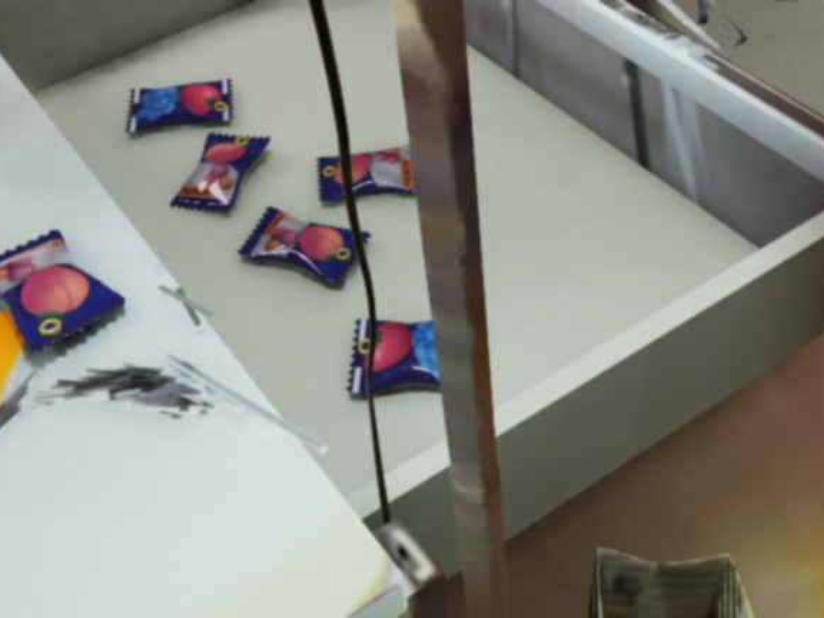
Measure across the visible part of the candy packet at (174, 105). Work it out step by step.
Real span ≈ 5.9 cm
Edges: (128, 111), (232, 99)
Span in the image = √((232 - 128)² + (111 - 99)²) = 105 px
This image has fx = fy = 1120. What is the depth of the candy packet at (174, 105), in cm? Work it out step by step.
Distance = focal length × real span / span in the image = 1120 × 5.9 / 105 = 62.9 cm
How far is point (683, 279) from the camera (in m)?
0.516
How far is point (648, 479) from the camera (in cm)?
121.3
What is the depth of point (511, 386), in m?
0.481
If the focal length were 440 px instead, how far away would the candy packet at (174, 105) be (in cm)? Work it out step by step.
Distance = focal length × real span / span in the image = 440 × 5.9 / 105 = 24.7 cm
